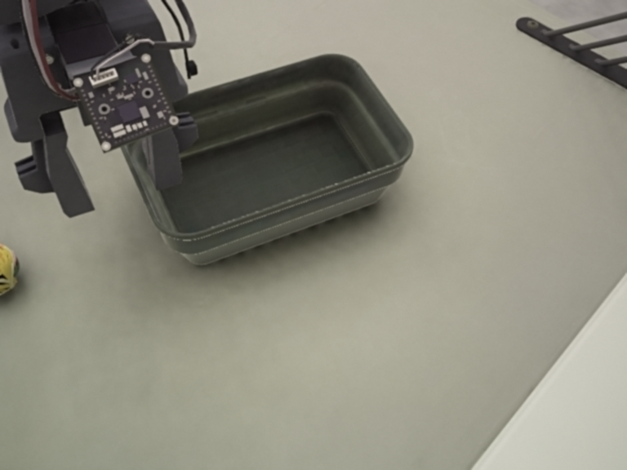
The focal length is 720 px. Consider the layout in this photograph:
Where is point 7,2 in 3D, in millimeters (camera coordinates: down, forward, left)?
(-102, 318, 135)

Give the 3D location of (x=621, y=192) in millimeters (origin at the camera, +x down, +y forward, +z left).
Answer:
(-30, 505, -215)

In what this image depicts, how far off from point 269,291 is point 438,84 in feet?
0.73

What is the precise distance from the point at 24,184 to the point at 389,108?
226mm

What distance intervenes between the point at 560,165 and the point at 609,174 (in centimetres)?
3.5

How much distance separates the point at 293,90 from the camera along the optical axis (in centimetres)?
50.4

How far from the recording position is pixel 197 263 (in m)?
0.45

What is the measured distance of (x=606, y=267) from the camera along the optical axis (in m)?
0.47

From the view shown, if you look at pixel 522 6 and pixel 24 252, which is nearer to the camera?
pixel 24 252

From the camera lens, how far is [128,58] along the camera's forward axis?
0.31 m

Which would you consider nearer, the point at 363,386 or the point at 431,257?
the point at 363,386

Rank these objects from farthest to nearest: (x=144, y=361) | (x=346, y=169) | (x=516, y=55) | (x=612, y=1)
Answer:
(x=612, y=1)
(x=516, y=55)
(x=346, y=169)
(x=144, y=361)

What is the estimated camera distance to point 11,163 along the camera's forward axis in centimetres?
49.1

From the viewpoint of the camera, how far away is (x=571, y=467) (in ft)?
0.30

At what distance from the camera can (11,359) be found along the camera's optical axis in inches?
16.22

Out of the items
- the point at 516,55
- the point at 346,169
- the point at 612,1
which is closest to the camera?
the point at 346,169

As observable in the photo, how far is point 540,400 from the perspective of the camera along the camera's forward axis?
95mm

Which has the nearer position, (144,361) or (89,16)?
(89,16)

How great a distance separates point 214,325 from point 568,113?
31.3 cm

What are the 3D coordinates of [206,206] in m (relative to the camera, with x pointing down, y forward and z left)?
(-0.019, 0.476, 0.071)

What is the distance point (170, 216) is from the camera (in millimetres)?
467

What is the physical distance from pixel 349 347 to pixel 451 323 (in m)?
0.07

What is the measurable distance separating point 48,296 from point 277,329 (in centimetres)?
14.0
